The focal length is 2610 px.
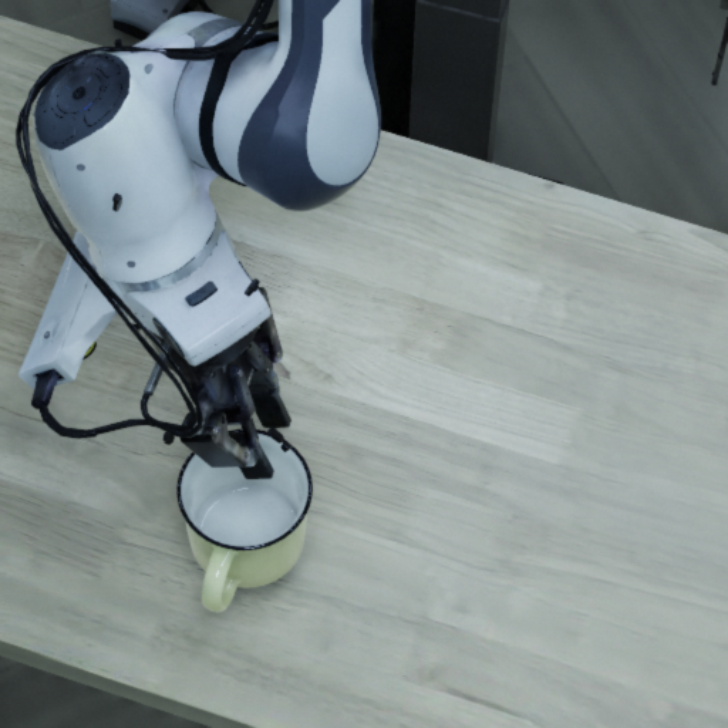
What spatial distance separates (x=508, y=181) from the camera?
2084mm

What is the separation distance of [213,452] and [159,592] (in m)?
0.16

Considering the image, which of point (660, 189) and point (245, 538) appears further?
point (660, 189)

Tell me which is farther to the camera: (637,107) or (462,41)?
(637,107)

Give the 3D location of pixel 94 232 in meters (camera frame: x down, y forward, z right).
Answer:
(-0.084, 1.668, -0.172)

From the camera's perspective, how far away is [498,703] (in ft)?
6.14

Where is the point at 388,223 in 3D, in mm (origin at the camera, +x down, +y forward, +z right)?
(-111, 2063, 20)

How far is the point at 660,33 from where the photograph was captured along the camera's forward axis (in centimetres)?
301.0

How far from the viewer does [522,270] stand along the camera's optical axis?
2.04 m

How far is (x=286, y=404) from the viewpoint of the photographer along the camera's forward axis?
198.4 centimetres

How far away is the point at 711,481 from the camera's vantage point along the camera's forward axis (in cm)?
196.0

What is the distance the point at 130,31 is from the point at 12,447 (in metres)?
1.11

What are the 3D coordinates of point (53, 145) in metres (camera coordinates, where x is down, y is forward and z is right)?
(-0.136, 1.630, -0.194)

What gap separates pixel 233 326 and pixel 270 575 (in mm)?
273

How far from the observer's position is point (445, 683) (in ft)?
6.16

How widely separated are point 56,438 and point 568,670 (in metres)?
0.42

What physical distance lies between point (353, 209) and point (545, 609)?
0.37 metres

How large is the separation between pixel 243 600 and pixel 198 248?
1.070ft

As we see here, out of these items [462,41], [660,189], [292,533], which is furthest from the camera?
[660,189]

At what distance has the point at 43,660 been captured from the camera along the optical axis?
1.89 meters

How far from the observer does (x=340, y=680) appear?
73.92 inches

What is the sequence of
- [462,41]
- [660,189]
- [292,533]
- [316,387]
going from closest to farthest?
[292,533], [316,387], [462,41], [660,189]

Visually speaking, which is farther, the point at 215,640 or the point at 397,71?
the point at 397,71
